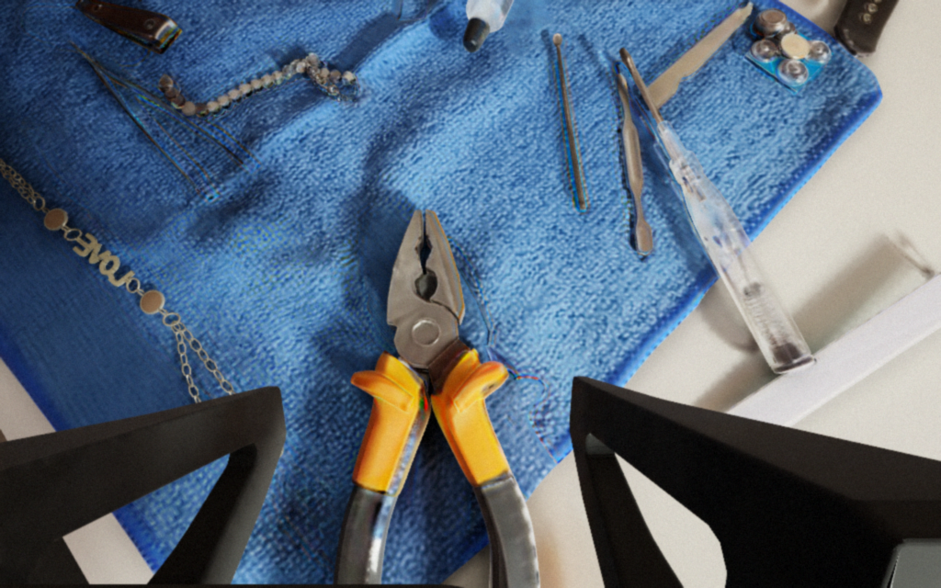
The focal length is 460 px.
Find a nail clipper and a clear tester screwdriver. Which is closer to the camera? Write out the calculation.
Nail clipper: pixel (156, 39), depth ≈ 18.7 cm
Clear tester screwdriver: pixel (729, 233), depth ≈ 16.0 cm
Compare the depths: 16.0 < 18.7
Closer: clear tester screwdriver
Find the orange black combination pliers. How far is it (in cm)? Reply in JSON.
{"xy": [398, 381], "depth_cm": 14.5}
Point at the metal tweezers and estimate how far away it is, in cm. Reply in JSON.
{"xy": [138, 89], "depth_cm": 18.6}
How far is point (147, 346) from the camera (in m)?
0.16
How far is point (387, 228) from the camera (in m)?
0.17
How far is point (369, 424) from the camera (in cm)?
14.1
